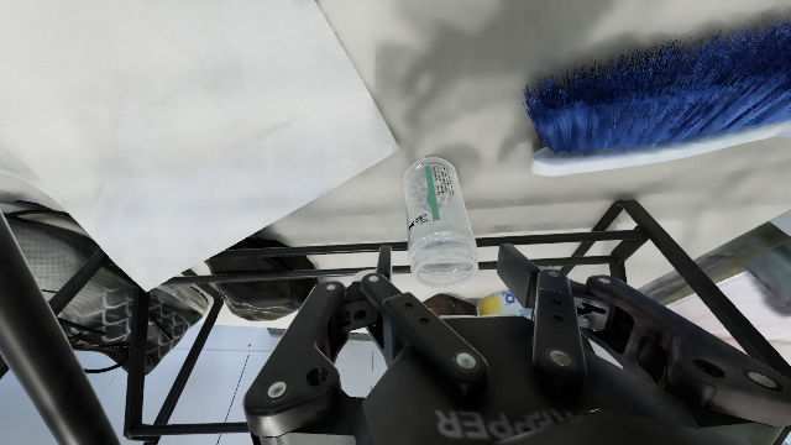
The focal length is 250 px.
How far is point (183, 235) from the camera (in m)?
0.22
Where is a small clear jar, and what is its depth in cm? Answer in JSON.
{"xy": [430, 183], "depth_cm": 19.3}
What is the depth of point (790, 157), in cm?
22.3
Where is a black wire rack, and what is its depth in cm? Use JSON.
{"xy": [134, 397], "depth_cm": 26.2}
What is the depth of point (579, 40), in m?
0.16
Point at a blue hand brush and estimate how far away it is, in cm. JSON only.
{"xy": [603, 116], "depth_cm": 15.4}
